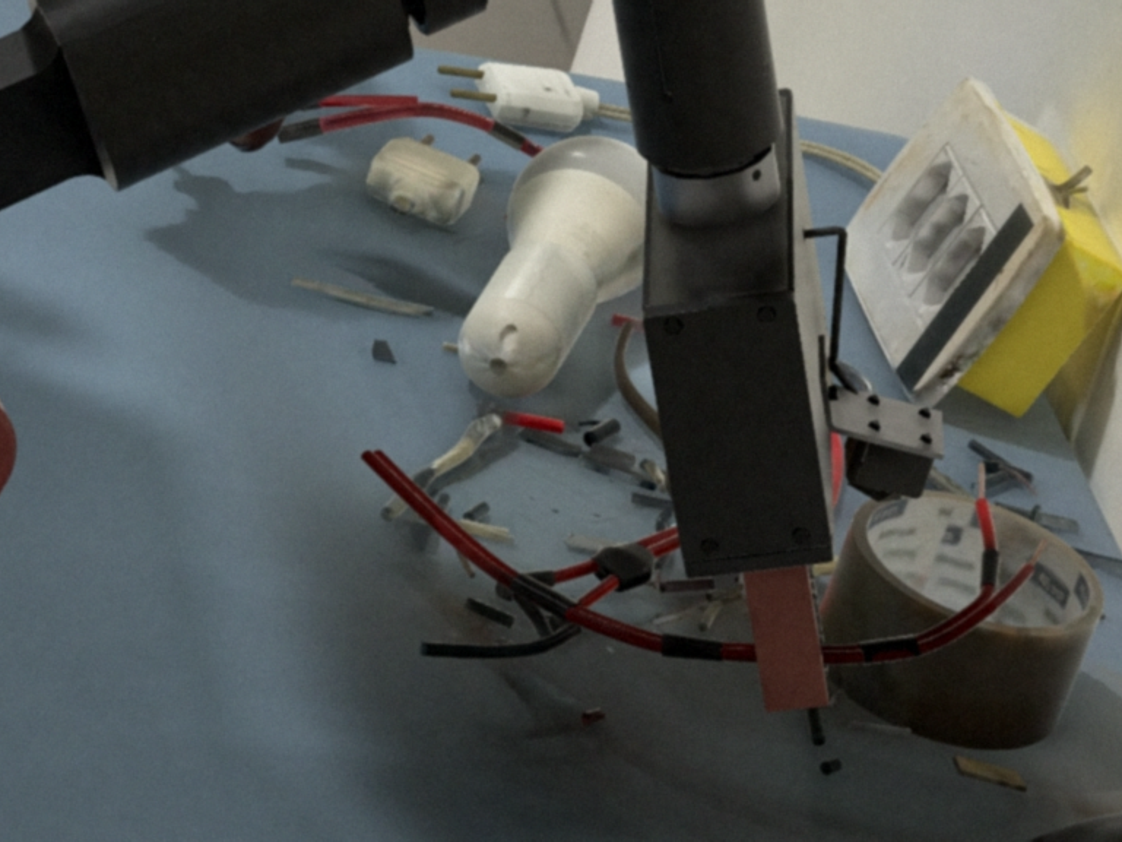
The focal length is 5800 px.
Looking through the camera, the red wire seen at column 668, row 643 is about 178 centimeters away.
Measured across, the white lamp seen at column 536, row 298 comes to 4 centimeters.
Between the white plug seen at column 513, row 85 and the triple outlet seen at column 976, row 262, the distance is 21 centimeters.
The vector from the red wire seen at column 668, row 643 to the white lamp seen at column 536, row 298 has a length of 23 centimeters.
